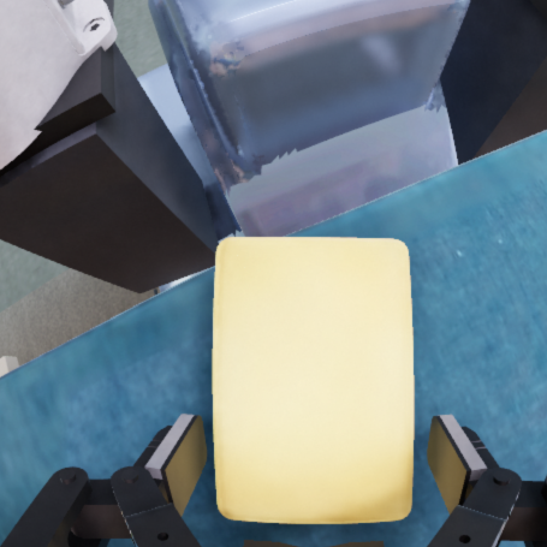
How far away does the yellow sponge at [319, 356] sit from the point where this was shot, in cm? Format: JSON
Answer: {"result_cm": 12.6}
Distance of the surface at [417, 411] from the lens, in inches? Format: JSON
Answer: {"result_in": 5.8}
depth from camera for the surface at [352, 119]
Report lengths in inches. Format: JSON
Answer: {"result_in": 11.4}
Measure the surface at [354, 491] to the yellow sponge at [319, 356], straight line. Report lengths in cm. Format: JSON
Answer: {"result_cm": 5.1}
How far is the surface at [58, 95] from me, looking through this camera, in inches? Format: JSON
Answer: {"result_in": 7.4}
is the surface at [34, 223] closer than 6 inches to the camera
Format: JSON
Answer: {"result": false}
